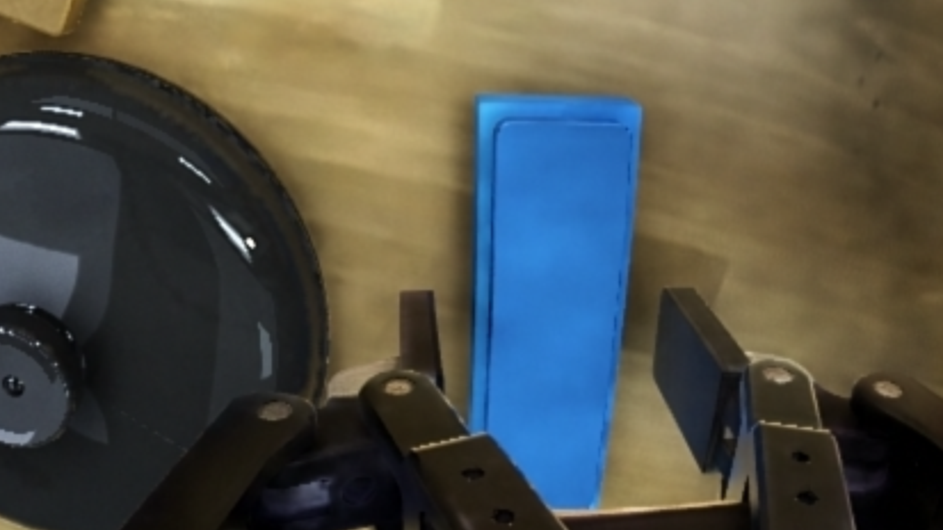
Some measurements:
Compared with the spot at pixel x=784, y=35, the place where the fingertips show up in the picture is lower.
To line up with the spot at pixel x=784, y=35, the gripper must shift right.
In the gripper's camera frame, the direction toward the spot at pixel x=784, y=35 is up.
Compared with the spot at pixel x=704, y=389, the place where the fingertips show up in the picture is higher.
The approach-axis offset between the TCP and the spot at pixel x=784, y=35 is 0.008 m.
